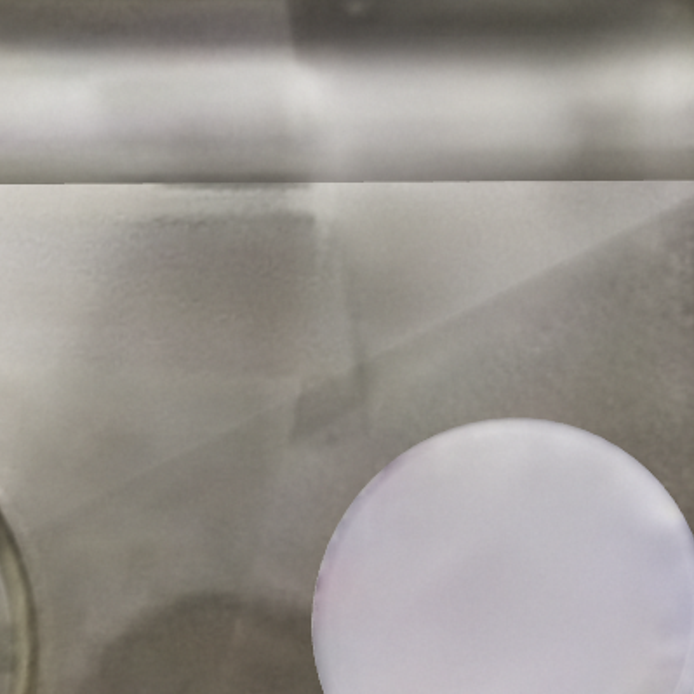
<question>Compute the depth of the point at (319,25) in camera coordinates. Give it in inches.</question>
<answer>It's 28.3 inches away.</answer>
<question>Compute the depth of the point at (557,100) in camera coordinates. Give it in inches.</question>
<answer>It's 28.4 inches away.</answer>
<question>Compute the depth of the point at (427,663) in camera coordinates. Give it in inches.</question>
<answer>It's 18.9 inches away.</answer>
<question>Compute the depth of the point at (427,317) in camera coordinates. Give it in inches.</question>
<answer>It's 28.2 inches away.</answer>
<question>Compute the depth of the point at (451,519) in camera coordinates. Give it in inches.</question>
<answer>It's 19.1 inches away.</answer>
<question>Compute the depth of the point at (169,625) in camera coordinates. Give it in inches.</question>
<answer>It's 27.7 inches away.</answer>
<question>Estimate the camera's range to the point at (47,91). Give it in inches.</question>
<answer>The point at (47,91) sits about 28.6 inches away.</answer>
